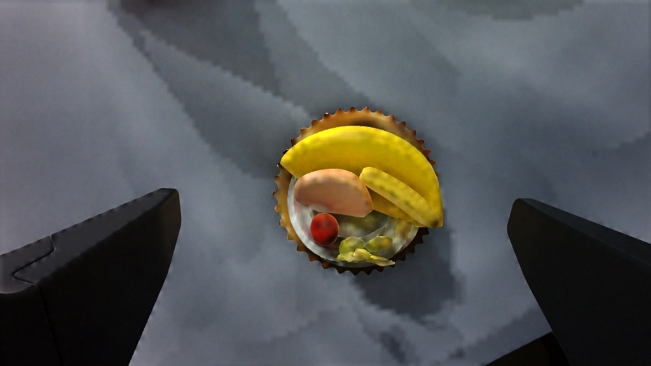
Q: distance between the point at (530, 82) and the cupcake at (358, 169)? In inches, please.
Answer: 4.7 inches.
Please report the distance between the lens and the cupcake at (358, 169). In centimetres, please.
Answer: 15.2 centimetres.
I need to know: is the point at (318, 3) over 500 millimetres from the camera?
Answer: No.
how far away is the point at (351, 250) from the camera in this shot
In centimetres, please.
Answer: 15.0 centimetres.
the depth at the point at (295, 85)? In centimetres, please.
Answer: 21.1 centimetres.
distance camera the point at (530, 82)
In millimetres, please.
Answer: 217 millimetres.
